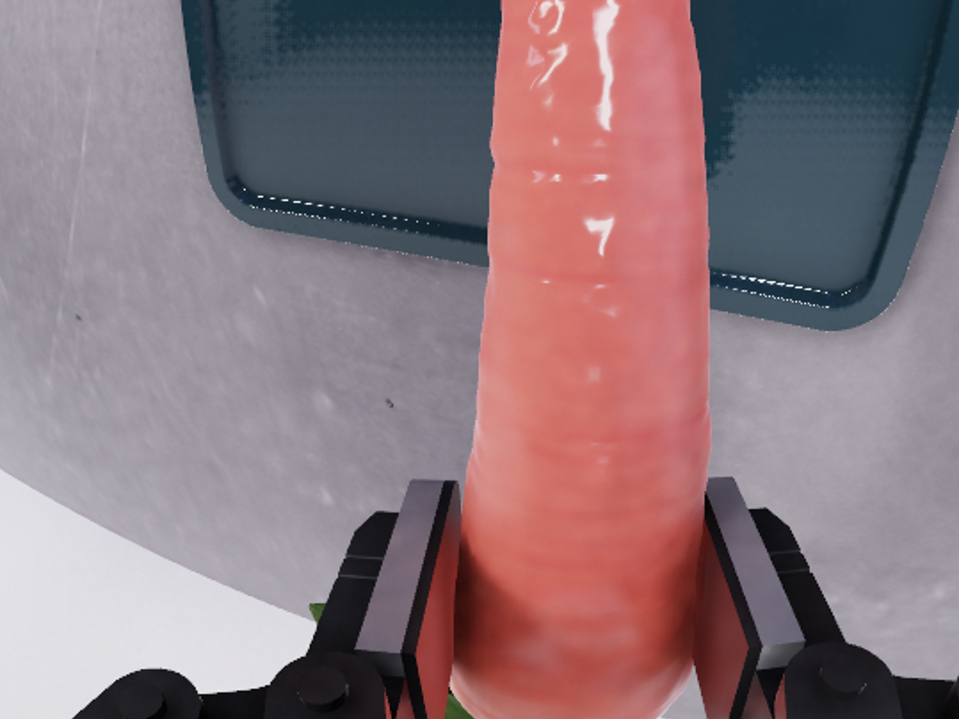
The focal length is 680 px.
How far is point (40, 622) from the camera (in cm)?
45.1
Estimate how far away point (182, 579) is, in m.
0.52
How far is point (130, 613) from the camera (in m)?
0.48
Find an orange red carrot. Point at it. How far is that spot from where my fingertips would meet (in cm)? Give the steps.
Where the fingertips would meet: pixel (573, 552), depth: about 9.7 cm
Orange red carrot: pixel (536, 597), depth: about 7.7 cm
Forward = object depth - fingertip depth = 7.7 - 9.7 = -2.0 cm
Right of the fingertips: about -0.5 cm
Down from the fingertips: about -0.1 cm
Distance = sqrt(forward^2 + right^2 + down^2) = sqrt((-2.0)^2 + (-0.5)^2 + (-0.1)^2) = 2.1 cm
